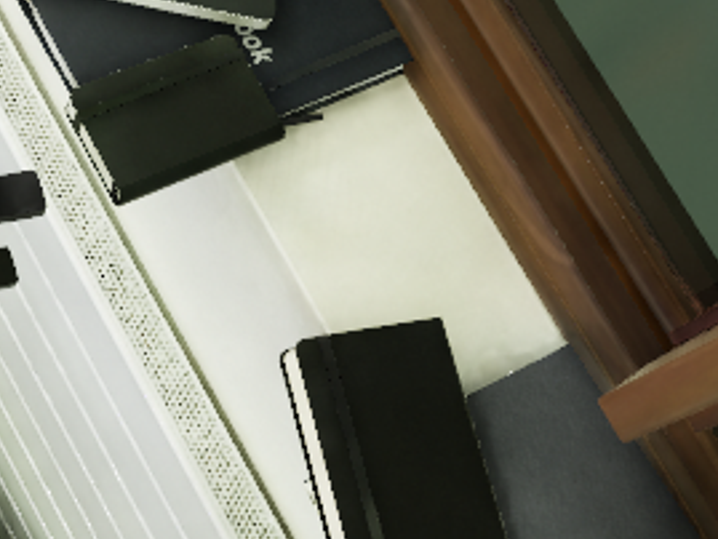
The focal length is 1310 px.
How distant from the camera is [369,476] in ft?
2.251

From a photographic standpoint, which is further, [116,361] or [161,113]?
[116,361]

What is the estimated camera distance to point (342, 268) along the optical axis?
76.0 cm

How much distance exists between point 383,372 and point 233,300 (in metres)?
0.147

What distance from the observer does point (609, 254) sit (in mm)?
829

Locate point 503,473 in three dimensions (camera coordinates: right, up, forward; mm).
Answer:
(80, -114, 739)

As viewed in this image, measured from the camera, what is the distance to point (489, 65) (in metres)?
0.851

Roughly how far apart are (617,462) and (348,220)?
0.211 m

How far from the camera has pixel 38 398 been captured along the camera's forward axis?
3.577ft

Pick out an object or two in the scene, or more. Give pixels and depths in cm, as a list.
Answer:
- black notebook (220, 110): 72.4 cm

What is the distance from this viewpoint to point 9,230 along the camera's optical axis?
0.977 meters

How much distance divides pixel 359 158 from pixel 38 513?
629 millimetres

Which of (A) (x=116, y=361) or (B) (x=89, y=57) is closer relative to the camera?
(B) (x=89, y=57)

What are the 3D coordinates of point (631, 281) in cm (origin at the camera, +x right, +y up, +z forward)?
(16.9, -0.7, 82.3)

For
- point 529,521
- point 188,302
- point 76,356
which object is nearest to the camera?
point 529,521

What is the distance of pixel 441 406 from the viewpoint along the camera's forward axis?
0.718 metres

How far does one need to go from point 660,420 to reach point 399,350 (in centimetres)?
14.3

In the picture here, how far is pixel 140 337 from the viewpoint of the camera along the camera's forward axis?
2.926ft
